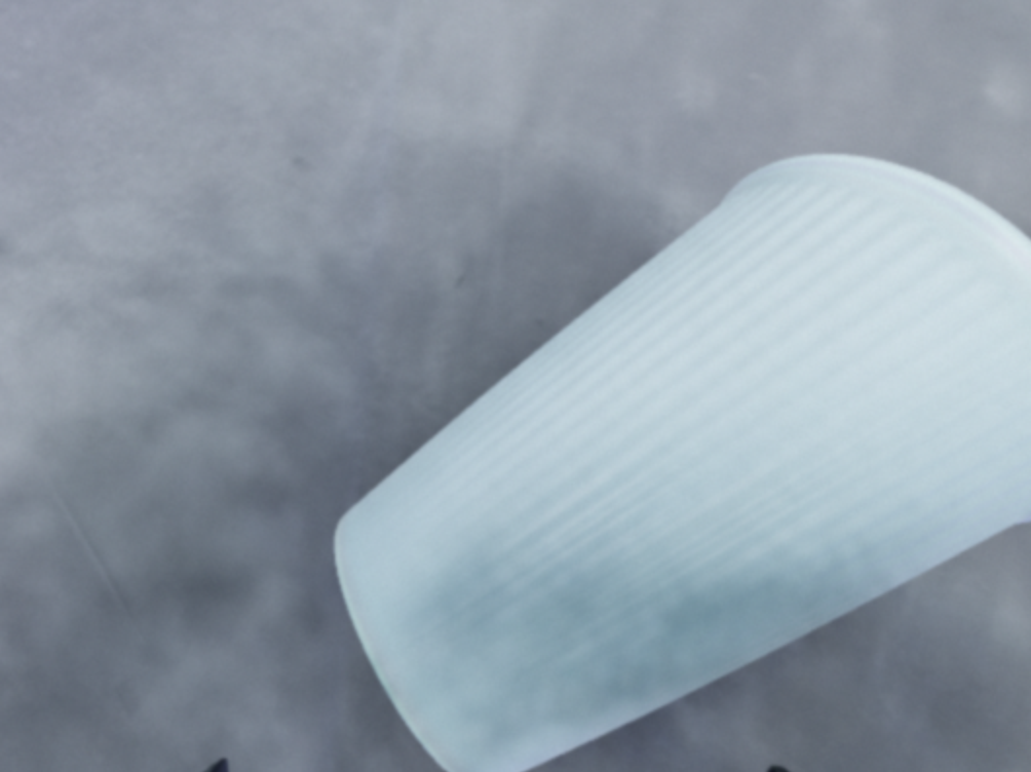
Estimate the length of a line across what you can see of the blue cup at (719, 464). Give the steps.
Physical size ~ 6.4 cm
Edges: (627, 277), (803, 635)
Size in pixels = sqrt((803 - 627)**2 + (635 - 277)**2) = 399 px
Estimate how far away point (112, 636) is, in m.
0.130
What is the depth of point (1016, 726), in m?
0.126
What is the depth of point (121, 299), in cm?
15.9
